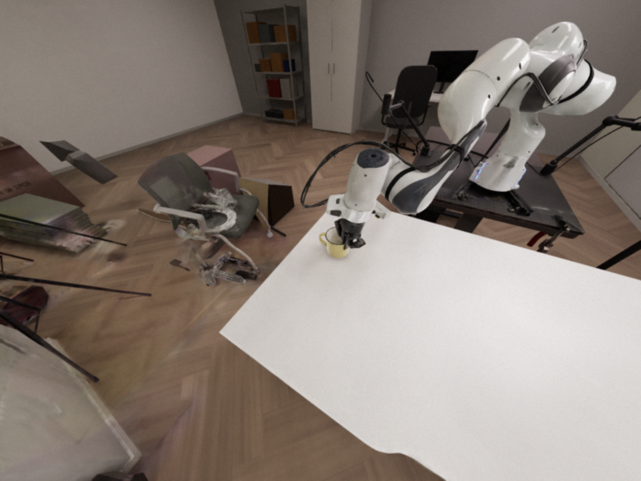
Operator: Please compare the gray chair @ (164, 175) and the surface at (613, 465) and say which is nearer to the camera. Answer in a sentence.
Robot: When the gray chair @ (164, 175) and the surface at (613, 465) are compared by distance to the camera, the closer is the surface at (613, 465).
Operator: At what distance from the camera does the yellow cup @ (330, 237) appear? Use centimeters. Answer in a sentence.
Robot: The distance between the camera and the yellow cup @ (330, 237) comes out to 75.8 cm.
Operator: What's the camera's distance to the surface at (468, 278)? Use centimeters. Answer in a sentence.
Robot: Seen from the camera, the surface at (468, 278) lies at a depth of 66.3 cm.
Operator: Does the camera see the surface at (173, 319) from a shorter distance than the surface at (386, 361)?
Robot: No.
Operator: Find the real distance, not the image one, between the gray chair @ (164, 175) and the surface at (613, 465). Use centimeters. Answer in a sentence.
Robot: The 3D distance between the gray chair @ (164, 175) and the surface at (613, 465) comes to 198.9 cm.
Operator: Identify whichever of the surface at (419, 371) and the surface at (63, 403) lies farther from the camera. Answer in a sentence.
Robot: Between the surface at (63, 403) and the surface at (419, 371), the one that lies farther from the camera is the surface at (63, 403).
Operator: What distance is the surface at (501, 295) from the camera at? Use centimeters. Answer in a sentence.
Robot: The surface at (501, 295) lies at roughly 61.6 cm from the camera.
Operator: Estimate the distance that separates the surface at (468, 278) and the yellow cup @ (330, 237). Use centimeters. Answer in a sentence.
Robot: The straight-line distance between the surface at (468, 278) and the yellow cup @ (330, 237) is 50.0 cm.
